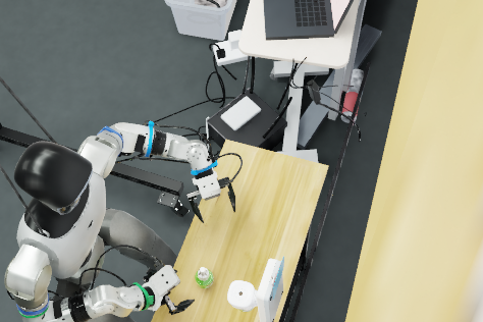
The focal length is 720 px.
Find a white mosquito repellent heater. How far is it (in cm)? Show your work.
Position in the image: (239, 302)
Edge pixels: (242, 281), (242, 309)
Apparent span = 309 - 281 = 28 px
Real span: about 5.9 cm
Depth = focal length * real span / apparent span = 720 * 5.9 / 28 = 151.7 cm
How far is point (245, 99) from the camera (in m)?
2.732
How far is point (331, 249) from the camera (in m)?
2.539
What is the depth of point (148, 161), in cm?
278.1
